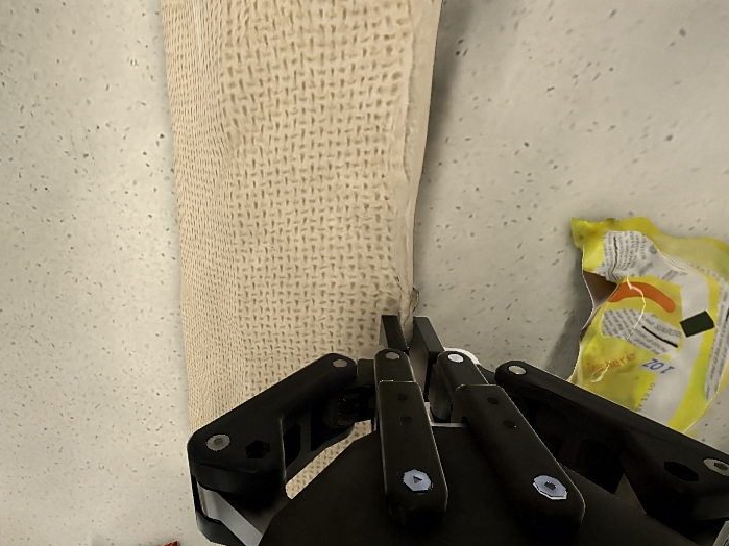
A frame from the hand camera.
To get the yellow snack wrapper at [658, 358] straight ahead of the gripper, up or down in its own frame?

Down.

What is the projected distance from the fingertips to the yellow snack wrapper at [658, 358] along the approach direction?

0.6 in.

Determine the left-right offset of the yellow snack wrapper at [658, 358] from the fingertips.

5.3 in right.

